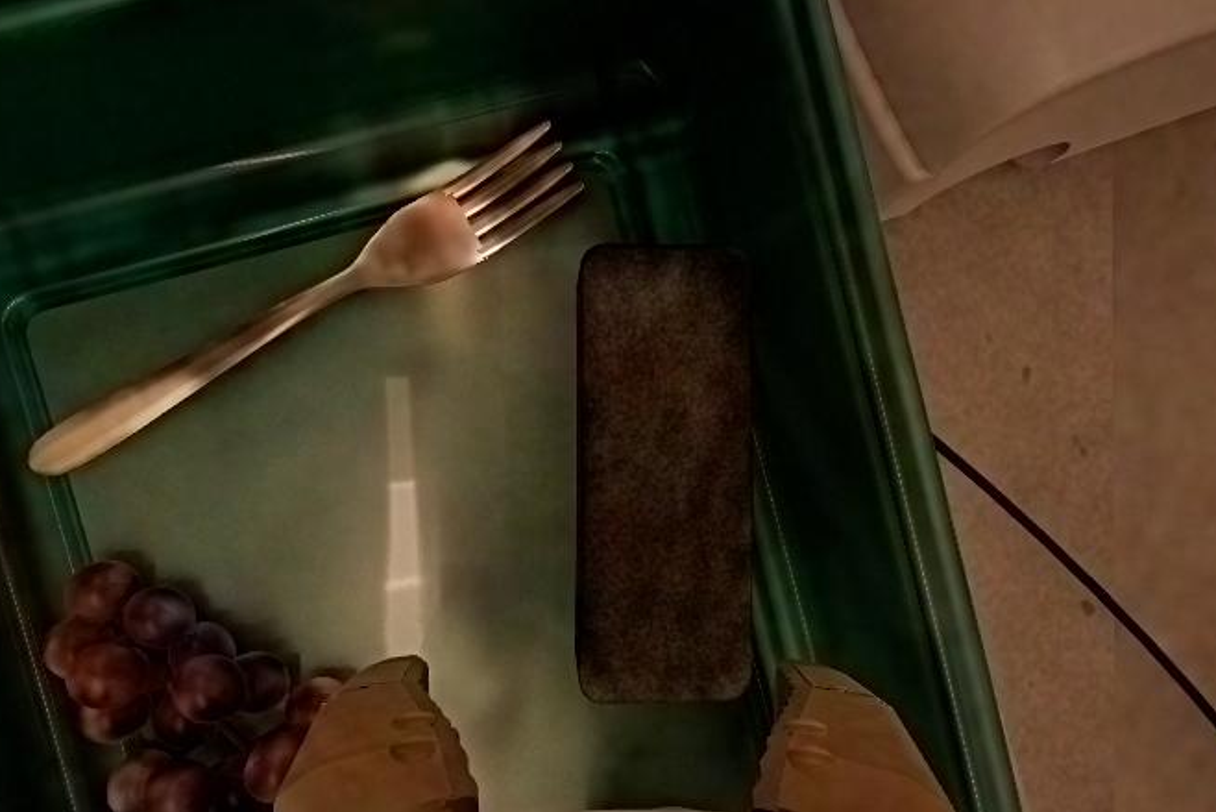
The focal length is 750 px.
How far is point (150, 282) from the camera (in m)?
0.225
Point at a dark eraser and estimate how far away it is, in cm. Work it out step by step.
Pixel: (631, 378)
Endpoints: (664, 244), (664, 702)
Size in the image = 702 − 244 = 458 px
Real size ≈ 12.5 cm
Distance from the camera = focal length × real size ÷ size in the image = 750 × 12.5 ÷ 458 = 20.5 cm
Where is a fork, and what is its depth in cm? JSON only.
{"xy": [437, 226], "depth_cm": 22.7}
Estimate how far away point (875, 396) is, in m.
0.170
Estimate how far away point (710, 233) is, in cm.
23.4
